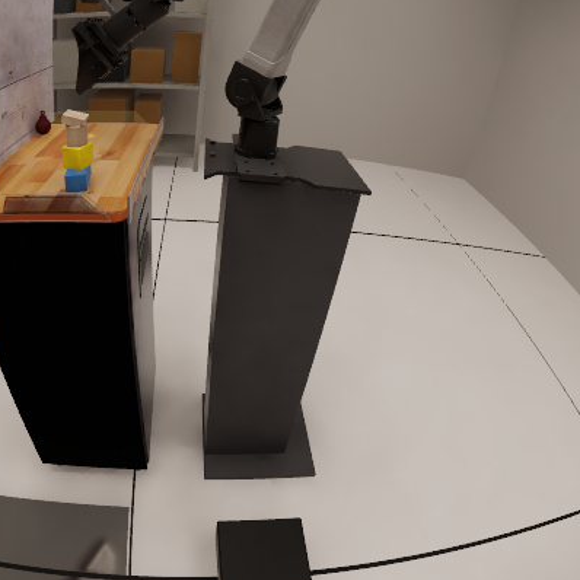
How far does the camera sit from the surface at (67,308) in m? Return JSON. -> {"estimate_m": 0.63}
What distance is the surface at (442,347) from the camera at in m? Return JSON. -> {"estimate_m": 1.60}
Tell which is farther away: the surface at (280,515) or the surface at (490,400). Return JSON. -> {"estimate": "surface at (490,400)"}
